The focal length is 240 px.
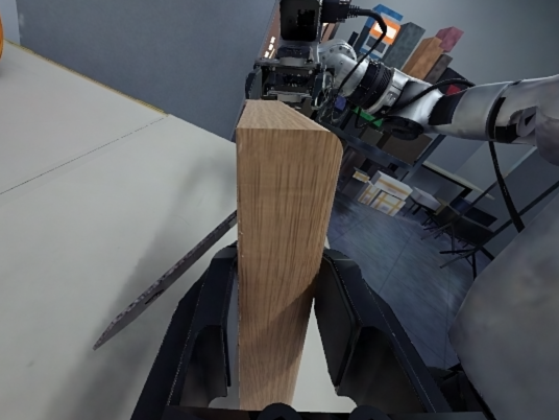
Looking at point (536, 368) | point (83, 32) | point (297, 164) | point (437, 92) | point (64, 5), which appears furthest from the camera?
point (83, 32)

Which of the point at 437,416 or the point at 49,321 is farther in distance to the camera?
the point at 49,321

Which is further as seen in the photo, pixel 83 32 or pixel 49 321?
pixel 83 32

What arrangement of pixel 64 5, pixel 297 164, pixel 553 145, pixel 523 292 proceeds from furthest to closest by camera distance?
pixel 64 5 → pixel 553 145 → pixel 523 292 → pixel 297 164

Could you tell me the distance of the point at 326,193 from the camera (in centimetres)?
6.5

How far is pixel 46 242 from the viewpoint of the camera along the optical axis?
19.7cm

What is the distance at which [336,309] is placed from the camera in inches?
2.66

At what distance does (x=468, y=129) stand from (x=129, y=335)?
0.438 m

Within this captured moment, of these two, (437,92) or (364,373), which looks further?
(437,92)

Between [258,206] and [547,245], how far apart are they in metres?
0.291

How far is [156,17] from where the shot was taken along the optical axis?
0.696 metres

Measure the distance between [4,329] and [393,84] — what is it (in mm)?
486

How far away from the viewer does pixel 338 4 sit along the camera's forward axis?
0.261 meters

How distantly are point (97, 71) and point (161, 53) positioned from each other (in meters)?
0.195

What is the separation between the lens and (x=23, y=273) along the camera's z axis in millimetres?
170

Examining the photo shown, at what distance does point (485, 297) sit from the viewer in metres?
0.270

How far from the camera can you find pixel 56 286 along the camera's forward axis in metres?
0.174

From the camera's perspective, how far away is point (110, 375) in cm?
14.8

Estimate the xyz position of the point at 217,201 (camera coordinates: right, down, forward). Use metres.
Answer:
(-0.103, -0.013, 0.378)

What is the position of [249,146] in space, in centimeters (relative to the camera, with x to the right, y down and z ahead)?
(-0.7, -1.4, 5.6)

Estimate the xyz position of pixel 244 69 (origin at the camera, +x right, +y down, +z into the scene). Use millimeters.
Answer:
(-145, -536, 943)

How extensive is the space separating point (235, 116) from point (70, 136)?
769 millimetres

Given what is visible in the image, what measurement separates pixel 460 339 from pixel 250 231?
0.335 m
